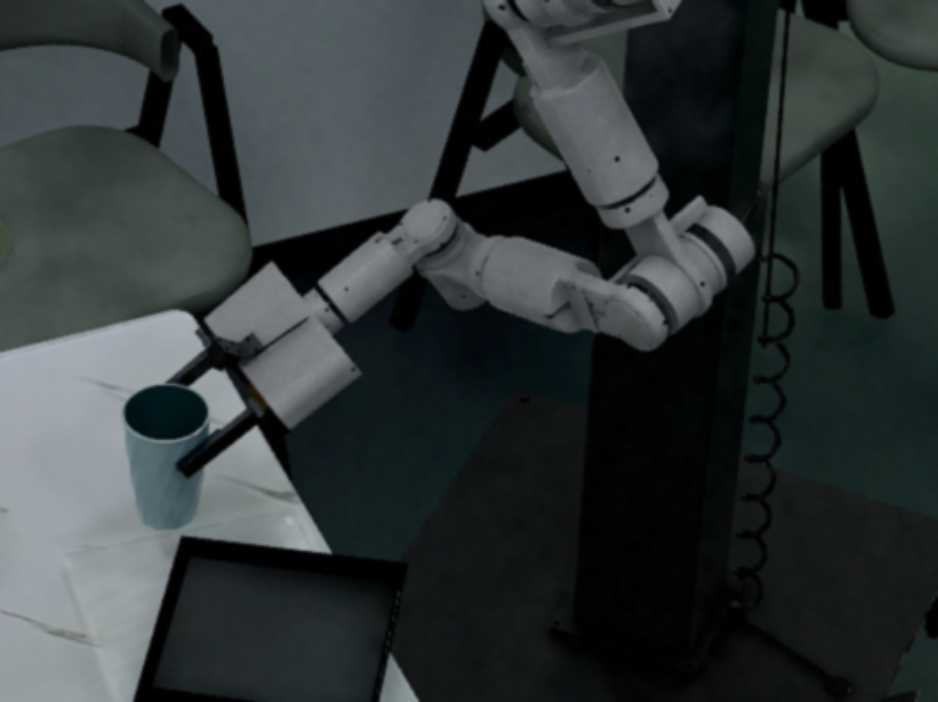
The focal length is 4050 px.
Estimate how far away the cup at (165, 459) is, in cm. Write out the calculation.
Physical size: about 14.3 cm
Edges: (165, 383), (165, 529)
Size in pixels = 529 - 383 = 146 px
Depth = focal length * physical size / size in pixels = 4050 * 14.3 / 146 = 396.7 cm
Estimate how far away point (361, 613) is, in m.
3.90
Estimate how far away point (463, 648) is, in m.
4.51
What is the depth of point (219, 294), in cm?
479.2
